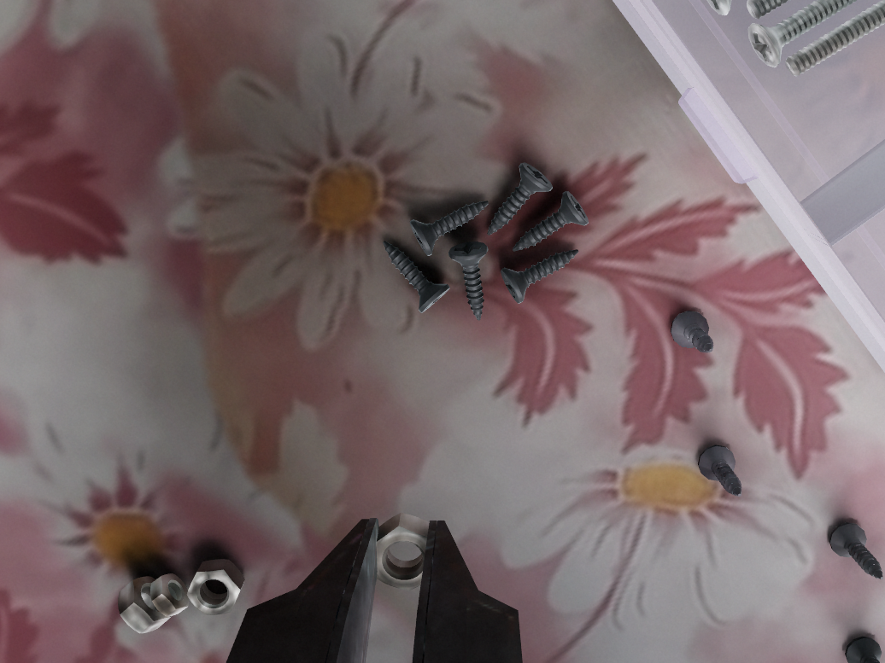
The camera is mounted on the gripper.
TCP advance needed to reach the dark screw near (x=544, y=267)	0.042 metres
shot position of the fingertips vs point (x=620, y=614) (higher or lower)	higher
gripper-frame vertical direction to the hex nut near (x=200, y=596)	down
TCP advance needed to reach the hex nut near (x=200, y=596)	0.036 metres
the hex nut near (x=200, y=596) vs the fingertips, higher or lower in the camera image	lower
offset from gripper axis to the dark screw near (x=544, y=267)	0.026 metres to the right; 0.034 metres up
